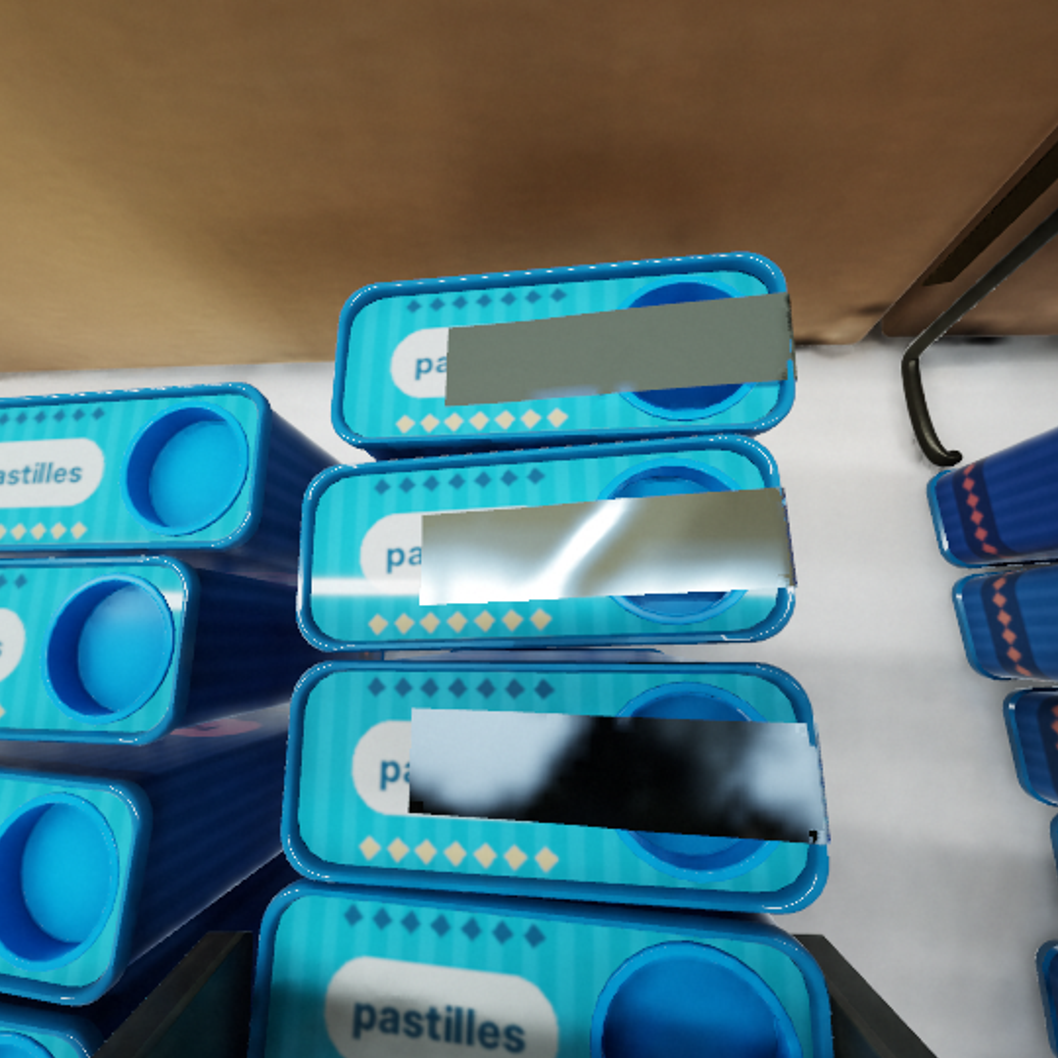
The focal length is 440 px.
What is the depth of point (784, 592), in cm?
6.7
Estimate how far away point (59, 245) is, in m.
0.135
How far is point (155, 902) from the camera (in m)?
0.078
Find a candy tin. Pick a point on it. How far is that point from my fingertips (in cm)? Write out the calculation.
Where the fingertips would meet: at (516, 930), depth ≈ 8.3 cm
Candy tin: at (4, 657), depth ≈ 8.4 cm
Forward = object depth - fingertip depth = 8.4 - 8.3 = 0.1 cm
Right of the fingertips ≈ -9.9 cm
Down from the fingertips ≈ -5.2 cm
Distance = sqrt(forward^2 + right^2 + down^2) = sqrt(0.1^2 + (-9.9)^2 + (-5.2)^2) = 11.2 cm
